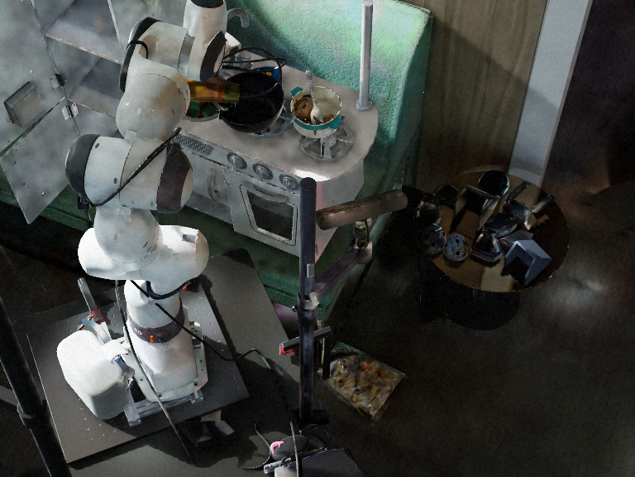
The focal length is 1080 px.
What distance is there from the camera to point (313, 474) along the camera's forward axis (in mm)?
2231

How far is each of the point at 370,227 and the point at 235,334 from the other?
83.4cm

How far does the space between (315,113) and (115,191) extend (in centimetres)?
92.5

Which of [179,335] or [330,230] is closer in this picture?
[179,335]

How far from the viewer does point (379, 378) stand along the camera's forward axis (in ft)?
10.470

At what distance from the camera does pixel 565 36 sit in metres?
2.916

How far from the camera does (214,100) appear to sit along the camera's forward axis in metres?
2.234

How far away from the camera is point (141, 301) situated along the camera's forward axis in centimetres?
220.2

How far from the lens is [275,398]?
7.826 feet

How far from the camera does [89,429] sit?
7.614 feet

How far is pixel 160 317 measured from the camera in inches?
88.40

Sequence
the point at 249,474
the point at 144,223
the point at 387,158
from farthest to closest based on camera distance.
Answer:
the point at 387,158, the point at 249,474, the point at 144,223

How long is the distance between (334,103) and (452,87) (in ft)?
2.247

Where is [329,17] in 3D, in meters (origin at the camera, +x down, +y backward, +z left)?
(-0.618, -3.027, -0.034)

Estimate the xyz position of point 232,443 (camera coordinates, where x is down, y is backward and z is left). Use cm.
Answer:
(44.0, -232.0, 18.2)

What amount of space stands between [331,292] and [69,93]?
887mm

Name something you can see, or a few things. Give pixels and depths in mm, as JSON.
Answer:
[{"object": "cream round container", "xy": [327, 104], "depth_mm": 2687}, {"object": "white rounded box", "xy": [87, 359], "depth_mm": 2286}, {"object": "grey bracket", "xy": [532, 253], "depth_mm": 2980}]

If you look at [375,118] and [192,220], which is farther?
[192,220]
